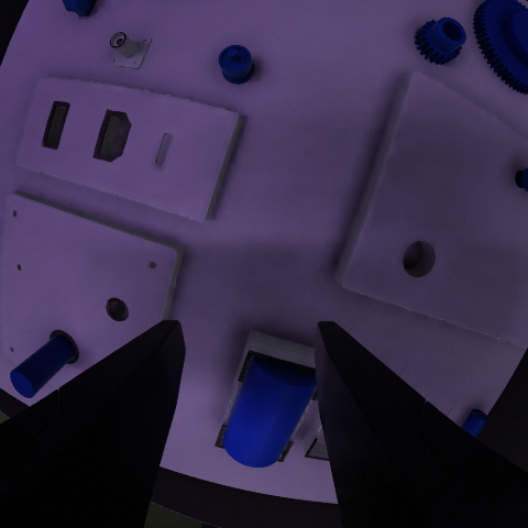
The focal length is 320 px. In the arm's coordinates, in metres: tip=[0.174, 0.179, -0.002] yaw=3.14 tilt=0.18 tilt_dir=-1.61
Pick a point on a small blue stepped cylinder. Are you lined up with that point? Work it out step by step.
Small blue stepped cylinder: pixel (240, 66)
Spot straight below the gripper: (260, 266)
Error right in the image ≈ -0.007 m
Error up in the image ≈ 0.089 m
Image right, in the arm's axes = (cos(yaw), sin(yaw)) = (cos(3.14), sin(3.14)) = (-1.000, 0.002)
Image up, in the arm's axes = (-sin(yaw), cos(yaw)) = (-0.002, -1.000)
Move = error right · image right + error up · image up = -0.007 · (-1.000, 0.002) + 0.089 · (-0.002, -1.000) = (0.007, -0.089) m
Target = tip + move = (0.174, 0.179) + (0.007, -0.089) = (0.181, 0.090) m
Length of the move = √(0.007² + (-0.089)²) = 0.089 m
Lined up (within 0.02 m)? 0.089 ≥ 0.02, so no
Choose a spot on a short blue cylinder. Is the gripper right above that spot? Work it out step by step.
Short blue cylinder: pixel (40, 371)
Spot straight below the gripper: (260, 266)
Error right in the image ≈ -0.107 m
Error up in the image ≈ -0.041 m
Image right, in the arm's axes = (cos(yaw), sin(yaw)) = (cos(3.14), sin(3.14)) = (-1.000, 0.002)
Image up, in the arm's axes = (-sin(yaw), cos(yaw)) = (-0.002, -1.000)
Move = error right · image right + error up · image up = -0.107 · (-1.000, 0.002) + (-0.041) · (-0.002, -1.000) = (0.107, 0.041) m
Target = tip + move = (0.174, 0.179) + (0.107, 0.041) = (0.281, 0.220) m
Length of the move = √(0.107² + 0.041²) = 0.115 m
Lined up (within 0.02 m)? 0.115 ≥ 0.02, so no
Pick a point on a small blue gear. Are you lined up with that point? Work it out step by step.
Small blue gear: pixel (444, 36)
Spot straight below the gripper: (260, 266)
Error right in the image ≈ 0.083 m
Error up in the image ≈ 0.111 m
Image right, in the arm's axes = (cos(yaw), sin(yaw)) = (cos(3.14), sin(3.14)) = (-1.000, 0.002)
Image up, in the arm's axes = (-sin(yaw), cos(yaw)) = (-0.002, -1.000)
Move = error right · image right + error up · image up = 0.083 · (-1.000, 0.002) + 0.111 · (-0.002, -1.000) = (-0.083, -0.111) m
Target = tip + move = (0.174, 0.179) + (-0.083, -0.111) = (0.091, 0.068) m
Length of the move = √((-0.083)² + (-0.111)²) = 0.139 m
Lined up (within 0.02 m)? 0.139 ≥ 0.02, so no
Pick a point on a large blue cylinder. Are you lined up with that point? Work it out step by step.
Large blue cylinder: pixel (263, 405)
Spot straight below the gripper: (260, 266)
Error right in the image ≈ 0.002 m
Error up in the image ≈ -0.054 m
Image right, in the arm's axes = (cos(yaw), sin(yaw)) = (cos(3.14), sin(3.14)) = (-1.000, 0.002)
Image up, in the arm's axes = (-sin(yaw), cos(yaw)) = (-0.002, -1.000)
Move = error right · image right + error up · image up = 0.002 · (-1.000, 0.002) + (-0.054) · (-0.002, -1.000) = (-0.002, 0.054) m
Target = tip + move = (0.174, 0.179) + (-0.002, 0.054) = (0.172, 0.233) m
Length of the move = √((-0.002)² + 0.054²) = 0.054 m
Lined up (within 0.02 m)? 0.054 ≥ 0.02, so no
